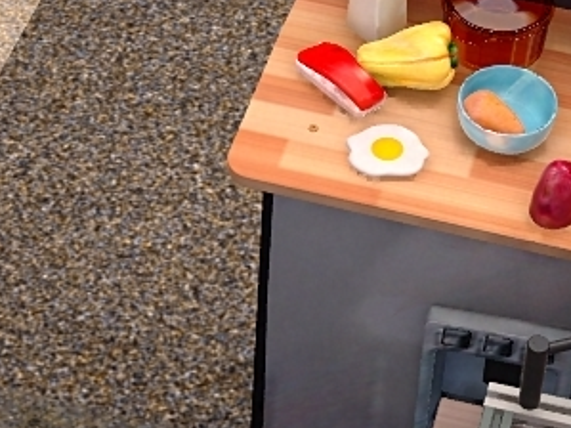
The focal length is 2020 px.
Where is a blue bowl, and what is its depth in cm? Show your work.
Position in the image: (520, 98)
Edge pixels: (458, 109), (557, 109)
Span in pixels = 557 - 458 = 99 px
Physical span: about 7.5 cm
Depth = focal length * physical span / span in pixels = 2020 * 7.5 / 99 = 153.0 cm
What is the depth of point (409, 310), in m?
1.525
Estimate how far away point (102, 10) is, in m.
2.320
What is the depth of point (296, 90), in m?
1.498
